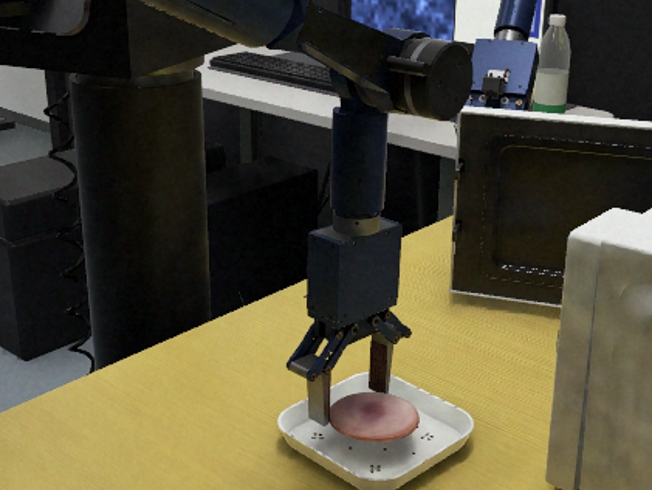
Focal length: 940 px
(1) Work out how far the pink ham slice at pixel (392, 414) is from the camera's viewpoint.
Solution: Approx. 34.9 inches.
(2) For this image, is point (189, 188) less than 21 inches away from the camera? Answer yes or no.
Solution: No.
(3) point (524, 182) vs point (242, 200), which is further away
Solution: Point (242, 200).
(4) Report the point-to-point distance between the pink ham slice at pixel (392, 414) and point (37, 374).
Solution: Approx. 68.4 inches.
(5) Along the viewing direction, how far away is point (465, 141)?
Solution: Approx. 44.0 inches.
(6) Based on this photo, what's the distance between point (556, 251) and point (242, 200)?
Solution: Approx. 52.3 inches.
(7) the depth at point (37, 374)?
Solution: Approx. 95.5 inches.
